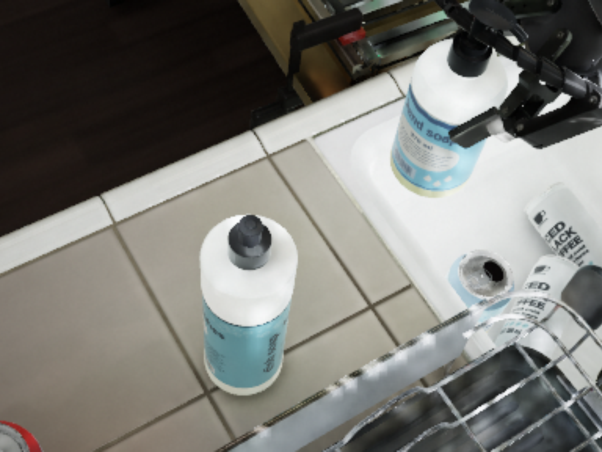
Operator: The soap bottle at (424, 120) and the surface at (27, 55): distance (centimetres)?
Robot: 161.5
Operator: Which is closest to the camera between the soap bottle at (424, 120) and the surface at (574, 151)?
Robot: soap bottle at (424, 120)
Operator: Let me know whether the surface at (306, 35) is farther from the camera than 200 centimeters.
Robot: No
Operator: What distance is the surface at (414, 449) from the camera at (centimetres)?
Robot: 67.9
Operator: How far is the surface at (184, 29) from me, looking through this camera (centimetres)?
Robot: 211.7
